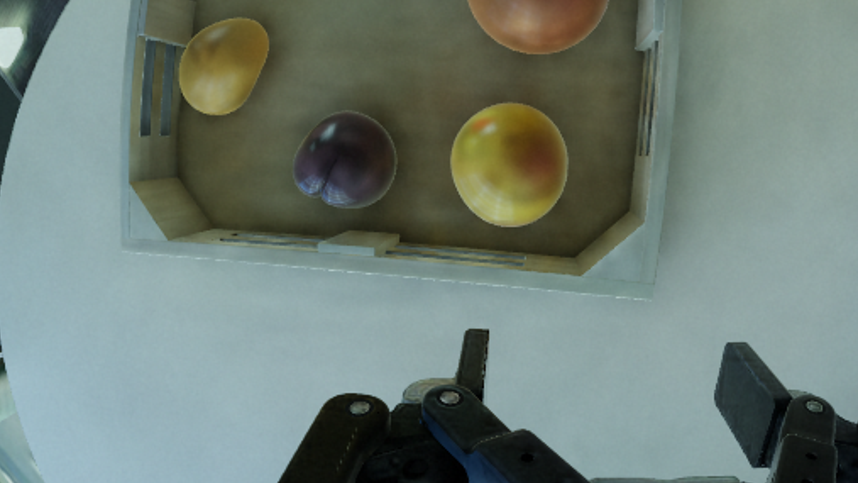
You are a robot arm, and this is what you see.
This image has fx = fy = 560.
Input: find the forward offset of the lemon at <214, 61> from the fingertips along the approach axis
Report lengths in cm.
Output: 12.3 cm
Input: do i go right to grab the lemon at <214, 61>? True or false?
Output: false
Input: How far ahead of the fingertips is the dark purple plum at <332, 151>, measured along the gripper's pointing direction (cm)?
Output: 10.6 cm
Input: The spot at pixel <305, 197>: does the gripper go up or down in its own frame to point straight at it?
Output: up
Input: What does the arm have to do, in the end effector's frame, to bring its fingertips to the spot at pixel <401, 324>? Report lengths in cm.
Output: left by 9.5 cm / down by 5.5 cm / forward by 15.1 cm
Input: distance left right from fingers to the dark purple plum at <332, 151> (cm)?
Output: left by 11.5 cm
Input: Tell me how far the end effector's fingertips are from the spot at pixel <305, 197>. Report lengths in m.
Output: 0.219 m
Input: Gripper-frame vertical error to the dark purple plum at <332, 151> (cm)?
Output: up by 5.4 cm
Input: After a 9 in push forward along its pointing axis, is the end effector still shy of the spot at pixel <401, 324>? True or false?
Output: false
